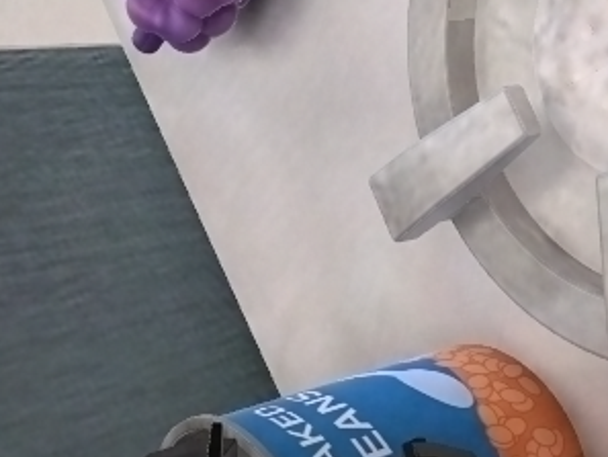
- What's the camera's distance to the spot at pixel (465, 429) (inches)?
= 9.1
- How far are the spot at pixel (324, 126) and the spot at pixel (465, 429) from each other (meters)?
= 0.105
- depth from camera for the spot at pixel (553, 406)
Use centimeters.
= 24.5
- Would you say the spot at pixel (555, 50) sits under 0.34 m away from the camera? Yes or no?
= yes
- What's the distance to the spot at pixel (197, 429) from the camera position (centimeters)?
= 22.3
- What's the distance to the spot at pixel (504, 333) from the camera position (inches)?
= 10.1
